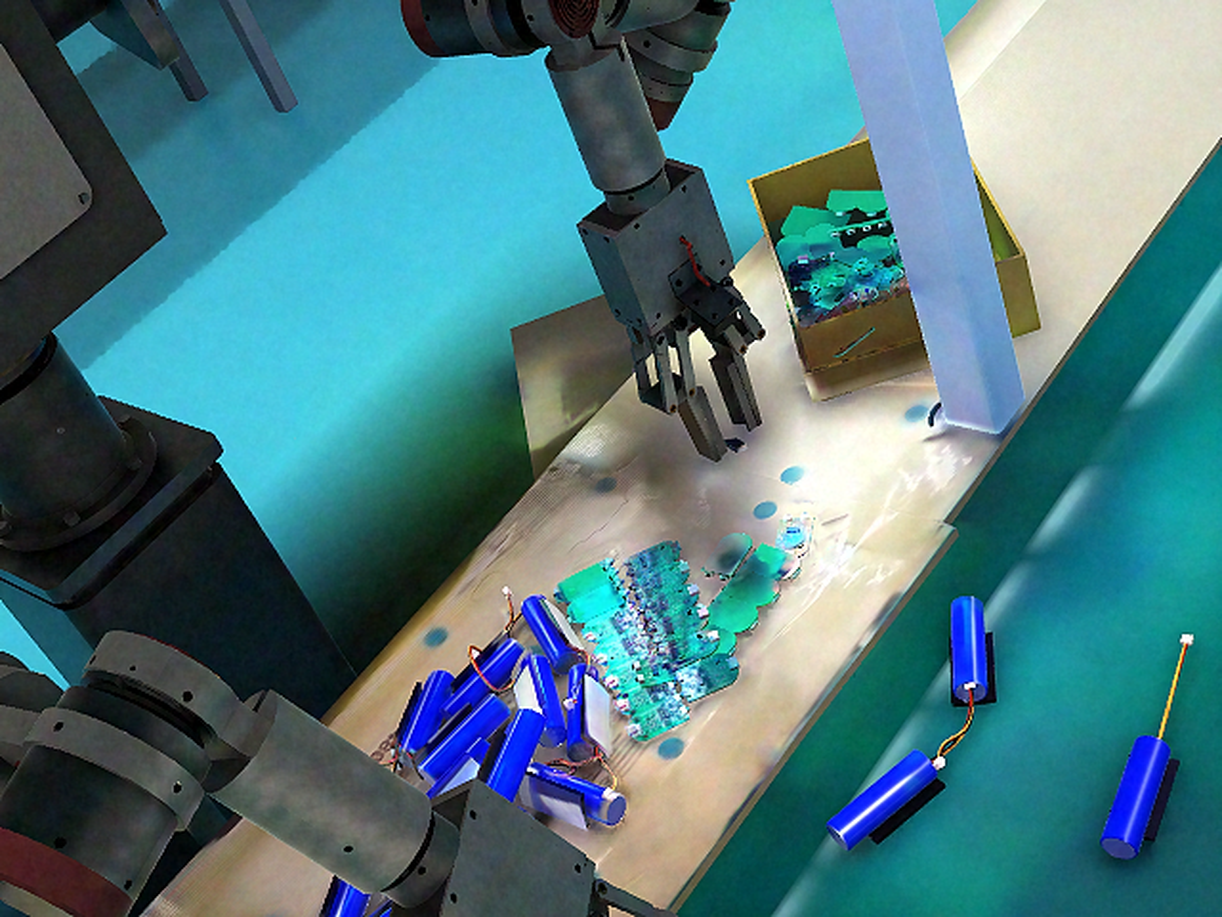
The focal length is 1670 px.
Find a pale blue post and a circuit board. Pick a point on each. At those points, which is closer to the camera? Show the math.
Pale blue post: pixel (894, 41), depth ~ 94.9 cm
Circuit board: pixel (646, 572), depth ~ 113.9 cm
Compare the depths: 94.9 < 113.9
Answer: pale blue post
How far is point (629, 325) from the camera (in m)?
1.121
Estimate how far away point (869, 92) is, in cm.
98.9
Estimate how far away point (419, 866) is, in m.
0.726
